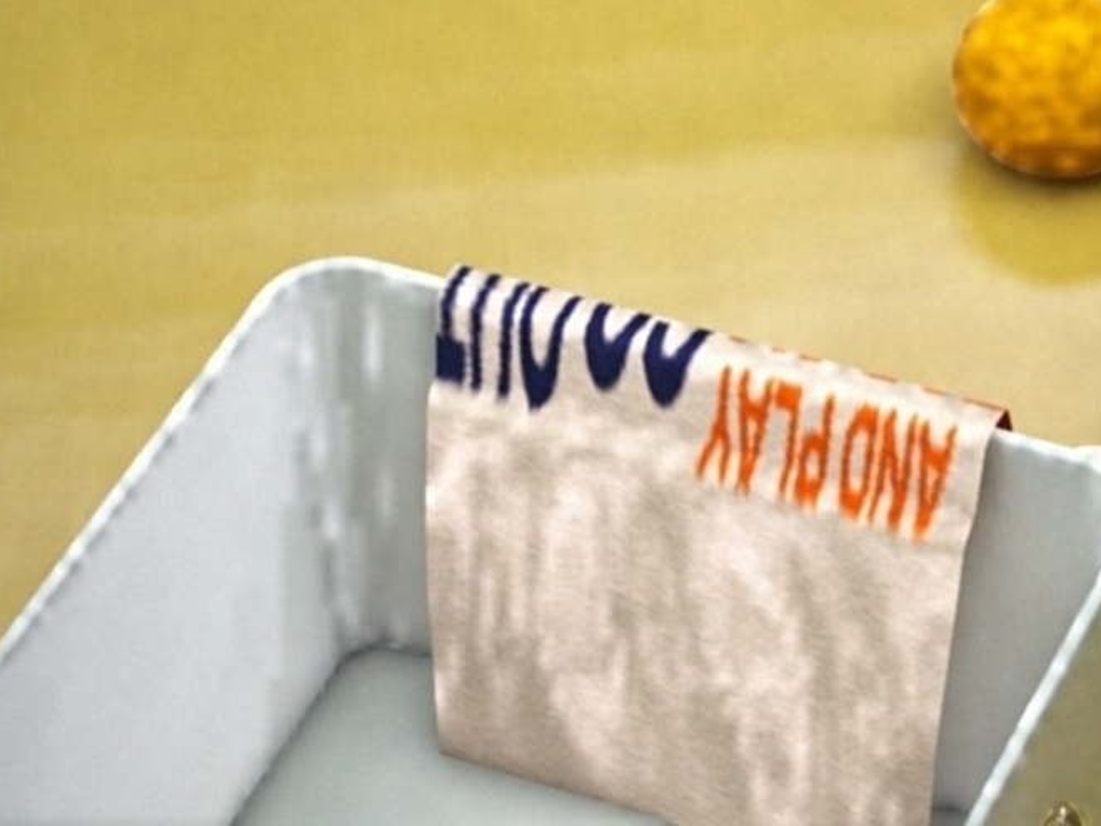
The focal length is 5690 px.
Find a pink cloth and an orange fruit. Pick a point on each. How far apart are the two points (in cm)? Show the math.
Pink cloth: pixel (726, 528), depth ≈ 172.4 cm
Orange fruit: pixel (1053, 47), depth ≈ 199.3 cm
Difference across the image ≈ 17.9 cm
Depth difference = 199.3 − 172.4 = 26.9 cm
Distance = √(difference across the image² + depth difference²) = √(17.9² + 26.9²) = 32.3 cm
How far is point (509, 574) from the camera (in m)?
1.762
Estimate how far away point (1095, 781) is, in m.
1.708
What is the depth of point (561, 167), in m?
2.038
